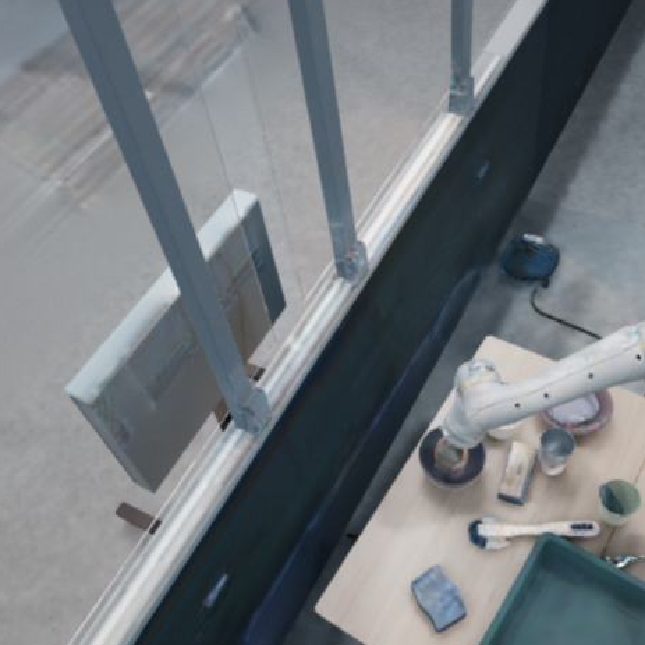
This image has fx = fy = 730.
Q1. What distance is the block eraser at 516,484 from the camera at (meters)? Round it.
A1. Its depth is about 1.5 meters.

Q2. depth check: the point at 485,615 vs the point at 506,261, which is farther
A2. I'd go with the point at 506,261.

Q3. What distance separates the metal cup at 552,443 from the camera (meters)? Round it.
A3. It's roughly 1.6 meters from the lens.

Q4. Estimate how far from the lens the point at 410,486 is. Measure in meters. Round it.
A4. Close to 1.6 meters.

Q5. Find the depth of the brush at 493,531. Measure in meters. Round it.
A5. Depth: 1.5 meters.

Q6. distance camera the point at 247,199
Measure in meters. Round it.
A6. Roughly 1.6 meters.

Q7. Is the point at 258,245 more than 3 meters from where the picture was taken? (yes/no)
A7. No.

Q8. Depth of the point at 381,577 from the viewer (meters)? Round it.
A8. Approximately 1.5 meters.

